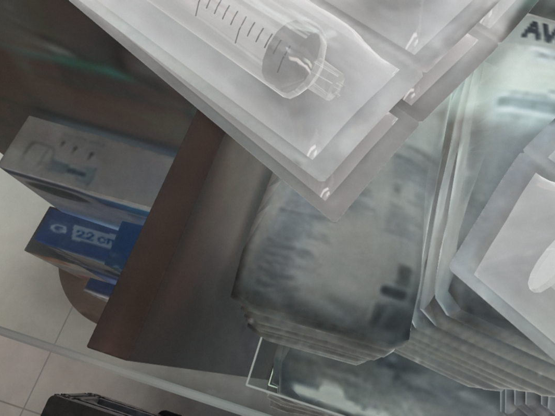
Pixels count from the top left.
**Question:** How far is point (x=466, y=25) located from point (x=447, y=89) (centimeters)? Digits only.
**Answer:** 2.5

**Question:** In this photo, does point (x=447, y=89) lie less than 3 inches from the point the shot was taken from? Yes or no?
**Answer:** No

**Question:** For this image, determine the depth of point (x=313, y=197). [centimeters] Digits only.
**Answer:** 14.2

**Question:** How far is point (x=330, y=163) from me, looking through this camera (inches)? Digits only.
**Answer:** 4.7

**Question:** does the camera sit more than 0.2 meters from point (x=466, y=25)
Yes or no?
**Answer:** No

